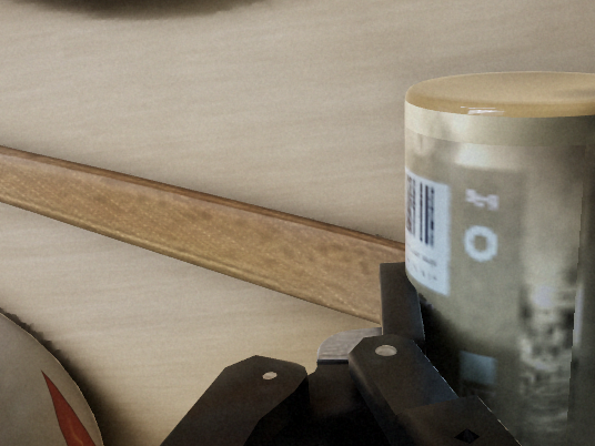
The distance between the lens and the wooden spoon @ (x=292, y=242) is 0.218 meters.
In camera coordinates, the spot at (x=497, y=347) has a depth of 0.135 meters.
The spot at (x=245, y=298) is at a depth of 0.243 meters.
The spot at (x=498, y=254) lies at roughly 0.130 meters from the camera.
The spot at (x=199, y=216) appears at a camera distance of 0.223 meters.
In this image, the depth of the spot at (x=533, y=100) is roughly 0.125 meters.
